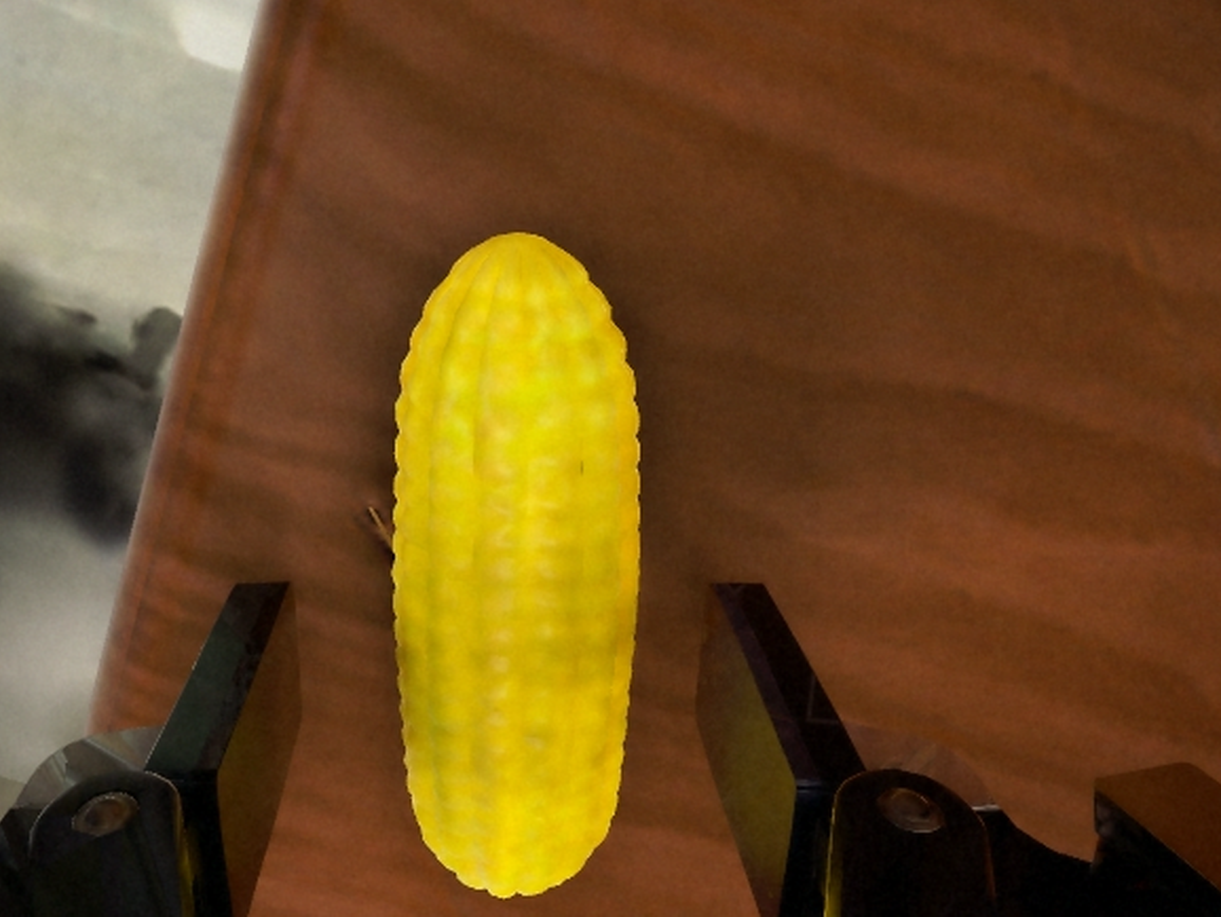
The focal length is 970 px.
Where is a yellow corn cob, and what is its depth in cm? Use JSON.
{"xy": [524, 784], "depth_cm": 11.5}
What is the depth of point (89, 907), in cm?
7.1
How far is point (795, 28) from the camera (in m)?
0.11
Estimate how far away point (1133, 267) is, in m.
0.12
